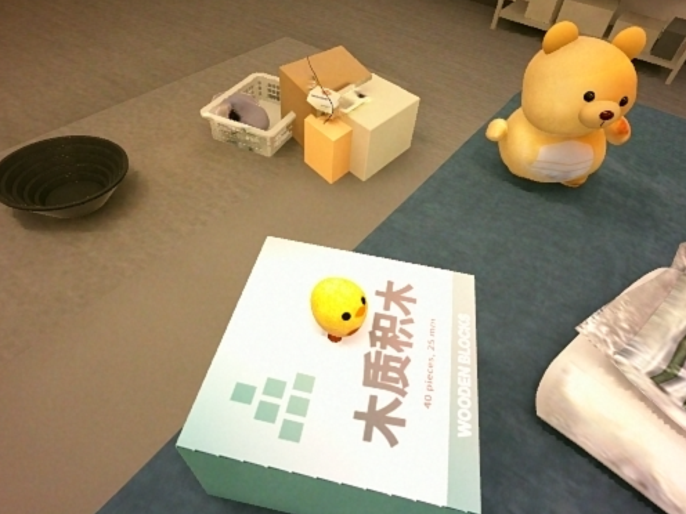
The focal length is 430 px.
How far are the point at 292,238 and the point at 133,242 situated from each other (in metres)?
0.517

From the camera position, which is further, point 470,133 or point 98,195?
point 470,133

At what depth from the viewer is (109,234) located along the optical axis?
1.467 m

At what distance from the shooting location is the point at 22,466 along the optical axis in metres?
0.978

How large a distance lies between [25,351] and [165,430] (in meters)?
0.454

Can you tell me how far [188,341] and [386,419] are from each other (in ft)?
3.532

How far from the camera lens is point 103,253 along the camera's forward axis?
55.44 inches

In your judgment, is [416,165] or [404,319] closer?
[404,319]

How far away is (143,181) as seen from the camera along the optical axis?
5.452 feet

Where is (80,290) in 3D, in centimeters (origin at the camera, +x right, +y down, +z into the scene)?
(-77.2, 10.0, 130.5)

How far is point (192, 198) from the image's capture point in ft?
5.306

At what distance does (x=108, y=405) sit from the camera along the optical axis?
1080 mm

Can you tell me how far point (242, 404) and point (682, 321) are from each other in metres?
0.376

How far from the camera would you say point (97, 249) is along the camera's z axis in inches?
55.85

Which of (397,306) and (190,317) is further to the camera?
(190,317)

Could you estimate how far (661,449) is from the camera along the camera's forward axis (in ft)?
1.016

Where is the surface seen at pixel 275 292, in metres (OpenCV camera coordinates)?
(-0.046, 0.024, 0.301)

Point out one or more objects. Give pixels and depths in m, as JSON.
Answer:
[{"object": "yellow bear toy", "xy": [582, 107], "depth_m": 0.431}, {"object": "small yellow chick toy", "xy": [331, 294], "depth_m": 0.259}, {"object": "black basin", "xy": [69, 167], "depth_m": 1.611}]
